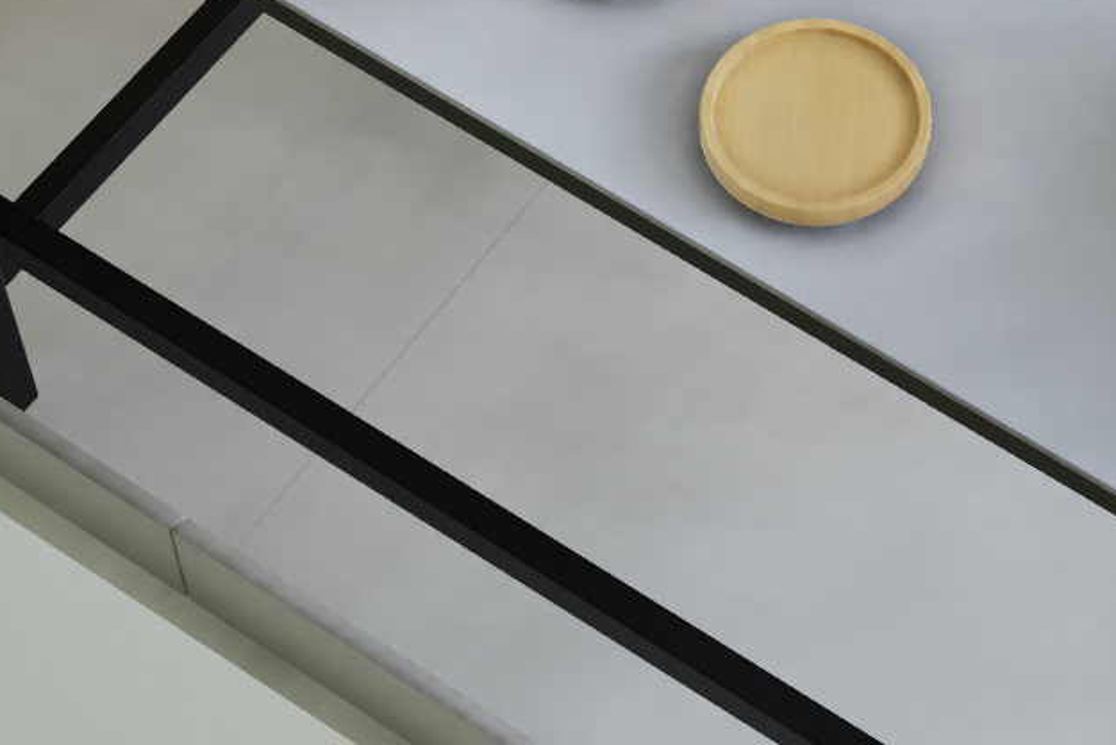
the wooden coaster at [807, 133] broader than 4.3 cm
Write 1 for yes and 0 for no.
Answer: 1
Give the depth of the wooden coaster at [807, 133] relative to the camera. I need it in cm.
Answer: 143
